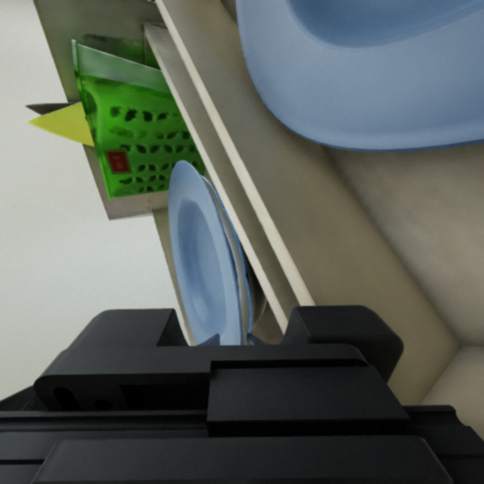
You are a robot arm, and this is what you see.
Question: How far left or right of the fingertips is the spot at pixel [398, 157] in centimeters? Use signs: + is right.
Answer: +8.8

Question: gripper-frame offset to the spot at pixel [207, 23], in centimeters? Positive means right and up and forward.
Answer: [-2.2, +23.5, +12.6]

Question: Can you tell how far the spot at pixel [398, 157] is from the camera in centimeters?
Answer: 10.3

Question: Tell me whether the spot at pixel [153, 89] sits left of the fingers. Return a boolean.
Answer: true

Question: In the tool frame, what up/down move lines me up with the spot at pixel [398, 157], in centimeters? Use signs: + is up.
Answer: +12.8

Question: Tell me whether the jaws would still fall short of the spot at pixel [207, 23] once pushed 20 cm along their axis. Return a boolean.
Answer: false

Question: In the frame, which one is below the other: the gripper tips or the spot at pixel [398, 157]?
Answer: the gripper tips

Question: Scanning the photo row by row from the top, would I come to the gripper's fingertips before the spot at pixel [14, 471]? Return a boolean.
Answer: true

